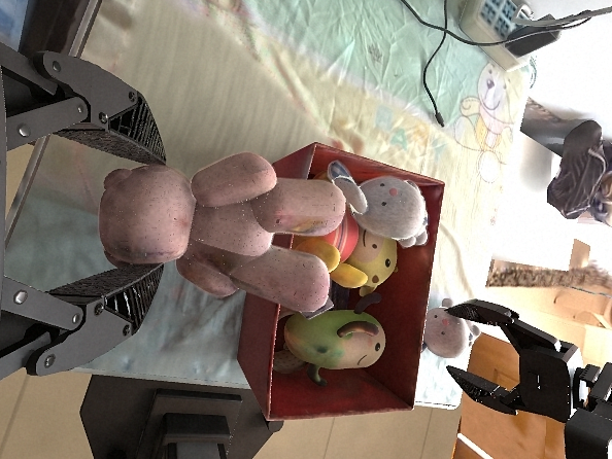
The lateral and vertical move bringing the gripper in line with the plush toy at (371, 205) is seventeen centimetres to the right and one centimetre up.
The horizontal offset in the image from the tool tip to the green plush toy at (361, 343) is sixteen centimetres to the right.
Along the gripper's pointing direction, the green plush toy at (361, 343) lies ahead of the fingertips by seventeen centimetres.
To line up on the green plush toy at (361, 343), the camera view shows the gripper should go down.
